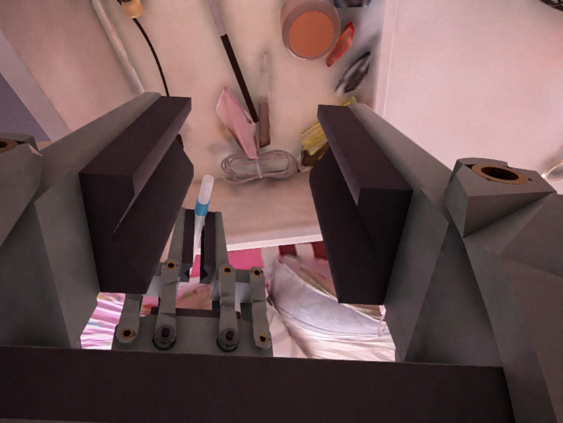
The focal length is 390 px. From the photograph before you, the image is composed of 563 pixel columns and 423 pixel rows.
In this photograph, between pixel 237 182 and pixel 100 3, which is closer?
pixel 100 3

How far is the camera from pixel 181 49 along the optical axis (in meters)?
0.314

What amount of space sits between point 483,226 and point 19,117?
0.748 m

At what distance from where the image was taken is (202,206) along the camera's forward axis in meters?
0.268

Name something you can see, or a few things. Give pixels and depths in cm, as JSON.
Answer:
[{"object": "white marker", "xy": [206, 193], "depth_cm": 26.0}, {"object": "slim brown stick", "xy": [262, 127], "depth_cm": 37.8}]

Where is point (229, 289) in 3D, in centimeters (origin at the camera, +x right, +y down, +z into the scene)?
(-3.2, 4.8, 23.7)

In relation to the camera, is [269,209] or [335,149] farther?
[269,209]

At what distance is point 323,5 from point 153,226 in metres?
0.249

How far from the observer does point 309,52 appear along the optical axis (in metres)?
0.293

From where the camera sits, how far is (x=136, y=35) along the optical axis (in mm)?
301

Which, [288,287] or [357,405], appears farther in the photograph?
[288,287]

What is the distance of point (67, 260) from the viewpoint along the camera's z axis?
0.051 m

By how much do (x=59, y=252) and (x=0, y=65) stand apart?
0.669 ft

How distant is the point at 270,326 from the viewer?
89.7 centimetres

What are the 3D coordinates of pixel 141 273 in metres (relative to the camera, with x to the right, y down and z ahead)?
(-0.023, 0.010, 0.062)

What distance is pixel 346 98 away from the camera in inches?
14.27

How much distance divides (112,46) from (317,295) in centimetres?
59.4

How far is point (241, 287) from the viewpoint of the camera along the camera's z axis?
252 millimetres
